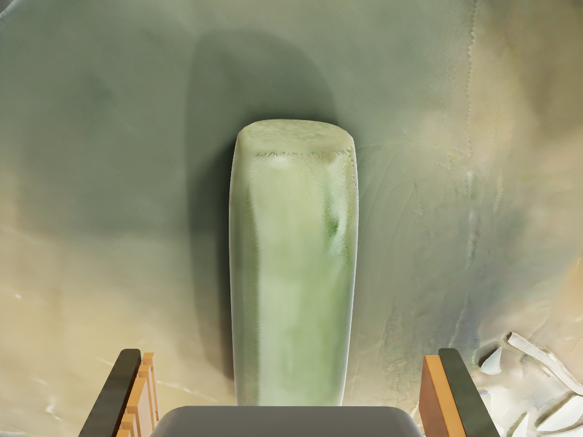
Of the spot at 179,309 and the spot at 70,117, the more remote from the camera is the spot at 179,309.
Of the spot at 407,305 and the spot at 575,434, the camera is closer to the spot at 407,305.
The actual distance between the wood chip at pixel 570,414 and the spot at 70,117 is close to 210 mm.
Looking through the camera, the wood chip at pixel 570,414 is about 253 mm away.
